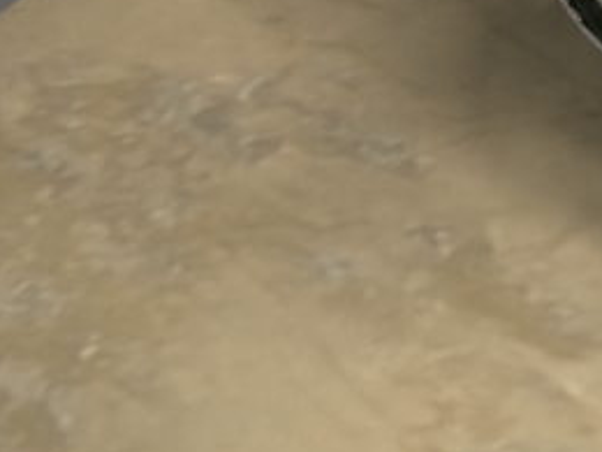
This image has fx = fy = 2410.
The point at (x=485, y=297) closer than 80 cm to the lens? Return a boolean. True
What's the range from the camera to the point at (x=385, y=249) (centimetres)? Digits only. 53.4
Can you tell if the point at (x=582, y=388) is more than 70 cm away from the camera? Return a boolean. False
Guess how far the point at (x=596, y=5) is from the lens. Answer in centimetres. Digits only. 47.8
